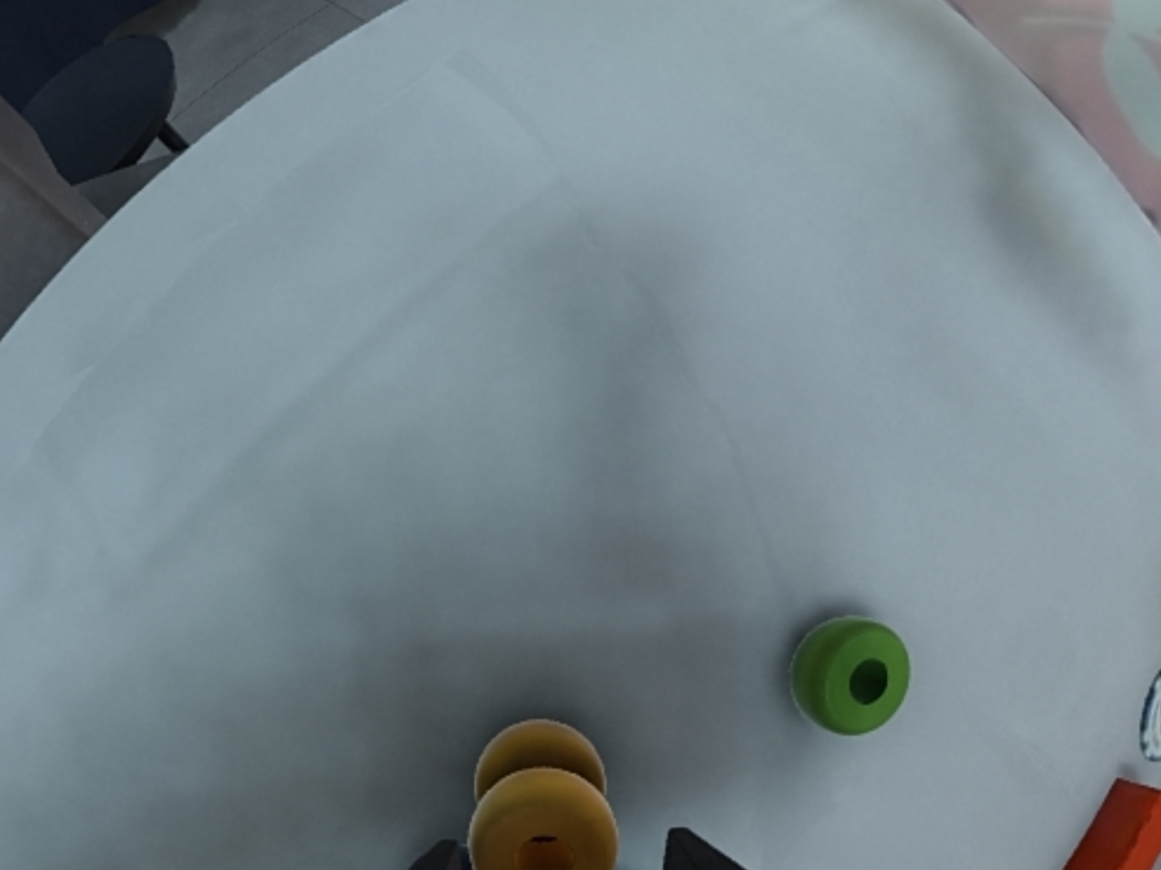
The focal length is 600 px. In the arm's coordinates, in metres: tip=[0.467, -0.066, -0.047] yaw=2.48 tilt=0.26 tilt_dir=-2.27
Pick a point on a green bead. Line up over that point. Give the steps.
Green bead: pixel (874, 684)
Going straight down, the gripper lands at: (553, 778)
Gap right in the picture ~ 0.075 m
Gap up in the picture ~ 0.021 m
Picture right, in the arm's axes = (cos(yaw), sin(yaw)) = (cos(2.48), sin(2.48)) = (-0.789, 0.614)
Picture up, in the arm's axes = (-sin(yaw), cos(yaw)) = (-0.614, -0.789)
Move = gap right * picture right + gap up * picture up = 0.075 * (-0.789, 0.614) + 0.021 * (-0.614, -0.789) = (-0.072, 0.029) m
Target = tip + move = (0.467, -0.066) + (-0.072, 0.029) = (0.395, -0.037) m
Distance to move = sqrt((-0.072)**2 + 0.029**2) = 0.078 m
Lined up before the move (within 0.02 m)? 0.078 >= 0.02, so no
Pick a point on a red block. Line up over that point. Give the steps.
Red block: pixel (1110, 816)
Going straight down, the gripper lands at: (553, 778)
Gap right in the picture ~ 0.195 m
Gap up in the picture ~ -0.053 m
Picture right, in the arm's axes = (cos(yaw), sin(yaw)) = (cos(2.48), sin(2.48)) = (-0.789, 0.614)
Picture up, in the arm's axes = (-sin(yaw), cos(yaw)) = (-0.614, -0.789)
Move = gap right * picture right + gap up * picture up = 0.195 * (-0.789, 0.614) + (-0.053) * (-0.614, -0.789) = (-0.121, 0.162) m
Target = tip + move = (0.467, -0.066) + (-0.121, 0.162) = (0.346, 0.096) m
Distance to move = sqrt((-0.121)**2 + 0.162**2) = 0.202 m
Lined up before the move (within 0.02 m)? 0.202 >= 0.02, so no
